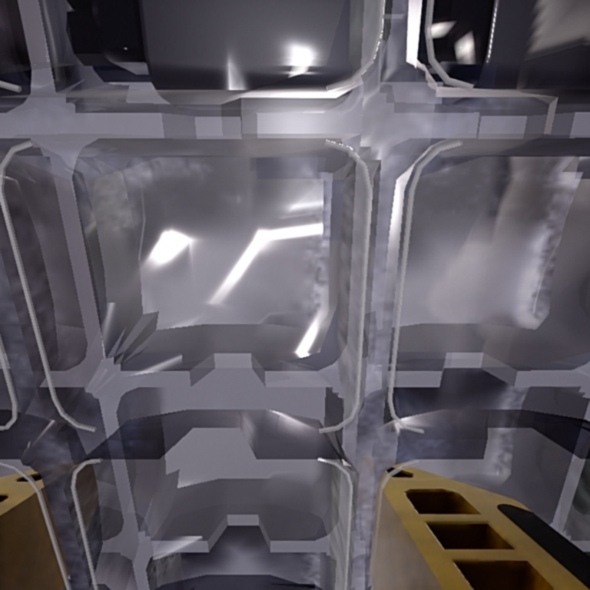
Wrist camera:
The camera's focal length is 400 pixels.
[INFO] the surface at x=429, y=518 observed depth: 7.0 centimeters.
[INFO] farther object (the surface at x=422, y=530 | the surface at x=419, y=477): The surface at x=419, y=477.
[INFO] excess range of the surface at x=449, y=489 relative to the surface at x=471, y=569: 2.3 centimeters.
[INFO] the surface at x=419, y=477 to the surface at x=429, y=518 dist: 1.8 centimeters.
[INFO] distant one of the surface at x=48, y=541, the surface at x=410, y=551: The surface at x=48, y=541.
